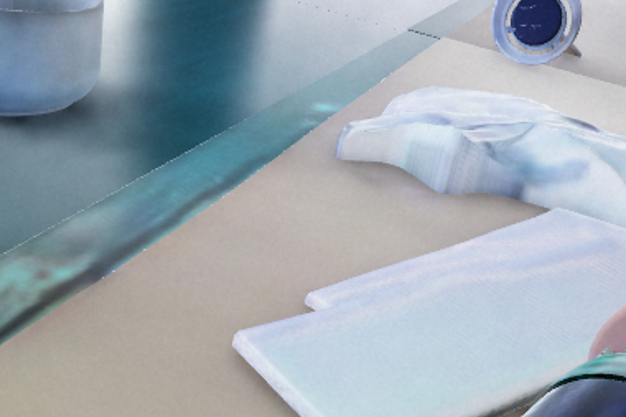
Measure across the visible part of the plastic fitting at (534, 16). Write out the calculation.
Actual size ~ 13.1 cm
Endpoints: (491, 25), (581, 8)
Size in the image = sqrt((581 - 491)**2 + (25 - 8)**2) = 92 px
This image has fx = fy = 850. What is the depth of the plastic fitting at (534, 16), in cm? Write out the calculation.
Depth = focal length * actual size / size in the image = 850 * 13.1 / 92 = 121.0 cm
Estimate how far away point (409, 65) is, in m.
1.060
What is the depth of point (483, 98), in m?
0.812
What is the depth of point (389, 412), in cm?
38.8
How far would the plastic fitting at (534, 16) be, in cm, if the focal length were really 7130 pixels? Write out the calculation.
Depth = focal length * actual size / size in the image = 7130 * 13.1 / 92 = 1015.2 cm
